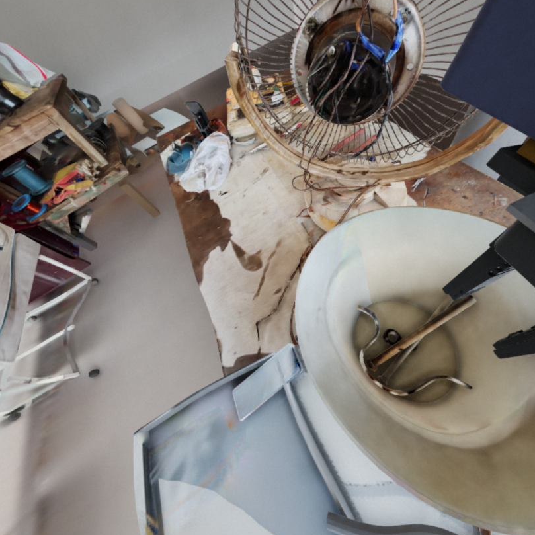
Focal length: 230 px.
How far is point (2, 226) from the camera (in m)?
1.147
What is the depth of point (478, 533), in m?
0.120
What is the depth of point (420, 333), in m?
0.168
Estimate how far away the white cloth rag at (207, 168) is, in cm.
72.1
